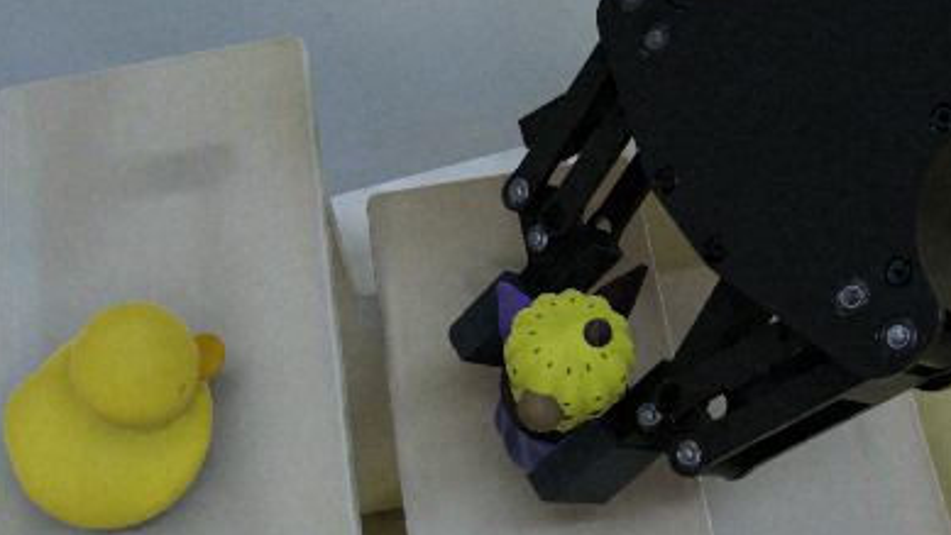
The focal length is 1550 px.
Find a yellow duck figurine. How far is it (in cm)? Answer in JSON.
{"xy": [72, 460], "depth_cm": 25.4}
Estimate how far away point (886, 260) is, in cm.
24.1
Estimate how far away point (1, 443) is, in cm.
27.7
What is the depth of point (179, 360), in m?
0.248
